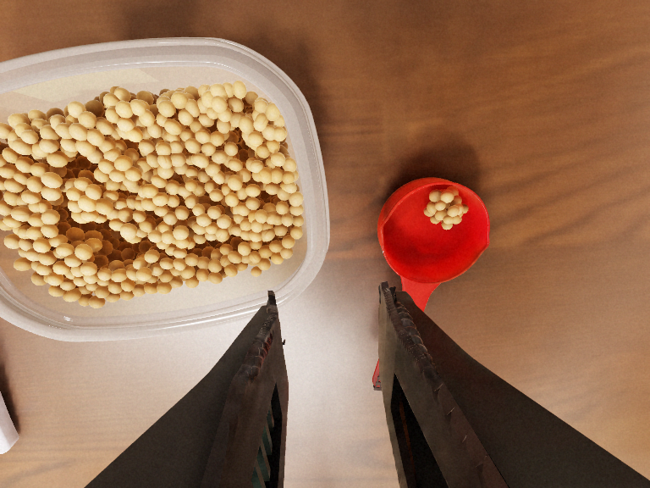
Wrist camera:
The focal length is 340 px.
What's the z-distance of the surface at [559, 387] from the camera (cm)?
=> About 29.5cm.
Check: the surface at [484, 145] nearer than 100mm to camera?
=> No.
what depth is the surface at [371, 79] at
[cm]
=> About 19.4cm.
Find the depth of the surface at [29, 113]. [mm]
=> About 149mm.
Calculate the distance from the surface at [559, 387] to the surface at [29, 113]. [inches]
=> About 16.0in.
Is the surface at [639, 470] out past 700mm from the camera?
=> No.
